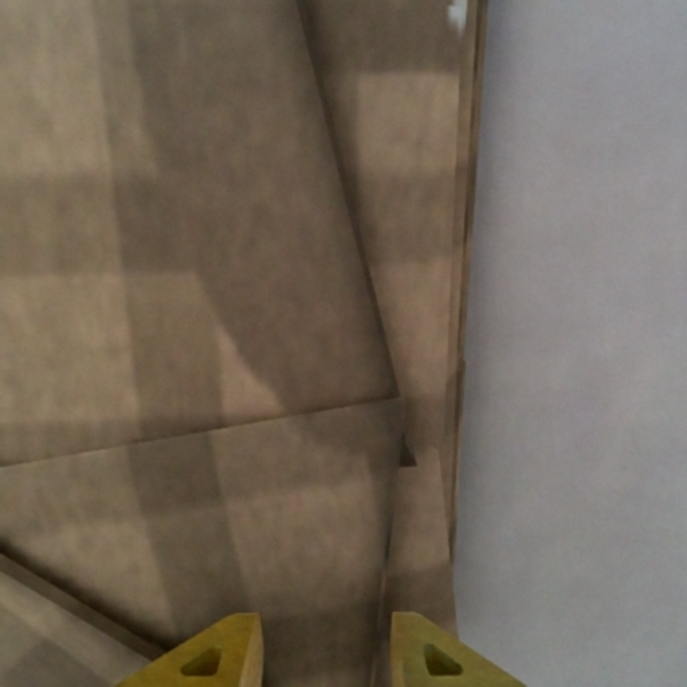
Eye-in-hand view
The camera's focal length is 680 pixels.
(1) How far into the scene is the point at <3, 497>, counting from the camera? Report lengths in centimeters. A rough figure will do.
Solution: 12 cm
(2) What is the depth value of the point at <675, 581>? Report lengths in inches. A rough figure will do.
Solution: 7 in
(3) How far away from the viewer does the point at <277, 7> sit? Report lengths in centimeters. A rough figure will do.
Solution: 10 cm
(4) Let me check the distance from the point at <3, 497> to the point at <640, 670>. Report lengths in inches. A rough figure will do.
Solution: 7 in
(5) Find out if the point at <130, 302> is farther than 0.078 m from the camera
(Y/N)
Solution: Y
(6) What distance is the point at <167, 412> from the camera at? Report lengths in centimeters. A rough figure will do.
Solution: 12 cm
